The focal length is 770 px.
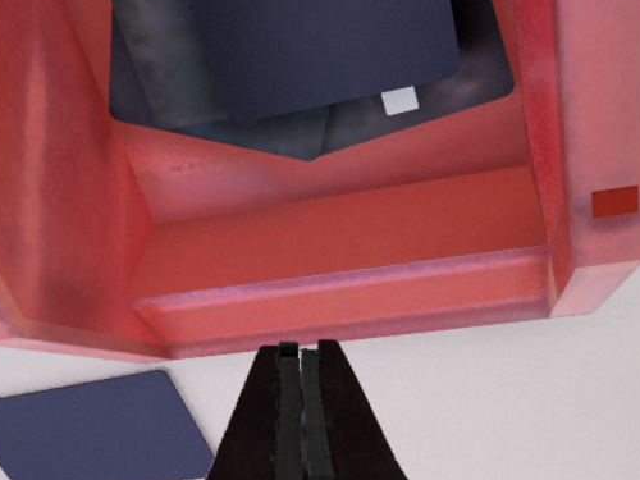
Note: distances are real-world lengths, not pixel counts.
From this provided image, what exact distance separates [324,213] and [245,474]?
0.431ft

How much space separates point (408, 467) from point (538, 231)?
0.13m

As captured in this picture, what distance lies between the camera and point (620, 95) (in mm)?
110

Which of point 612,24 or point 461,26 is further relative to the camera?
point 461,26

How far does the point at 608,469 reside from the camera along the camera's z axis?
0.26 meters

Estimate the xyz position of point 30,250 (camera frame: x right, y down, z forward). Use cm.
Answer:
(-5.9, 0.2, 15.5)

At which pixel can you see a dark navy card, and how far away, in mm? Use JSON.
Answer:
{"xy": [109, 451], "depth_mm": 277}

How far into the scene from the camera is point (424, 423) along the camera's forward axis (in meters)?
0.26

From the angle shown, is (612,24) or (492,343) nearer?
(612,24)

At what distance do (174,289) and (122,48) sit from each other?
0.196ft

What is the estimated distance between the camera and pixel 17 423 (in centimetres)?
27.3

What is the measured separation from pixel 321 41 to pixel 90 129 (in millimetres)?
62

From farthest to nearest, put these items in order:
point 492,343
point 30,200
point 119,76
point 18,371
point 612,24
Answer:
point 18,371, point 492,343, point 119,76, point 30,200, point 612,24

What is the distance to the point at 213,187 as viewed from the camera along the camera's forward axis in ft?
0.69

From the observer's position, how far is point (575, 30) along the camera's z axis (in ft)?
0.34

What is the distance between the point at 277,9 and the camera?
16.7cm

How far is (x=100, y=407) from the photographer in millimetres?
265

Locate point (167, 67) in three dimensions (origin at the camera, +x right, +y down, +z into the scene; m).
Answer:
(-0.036, -0.041, 0.184)
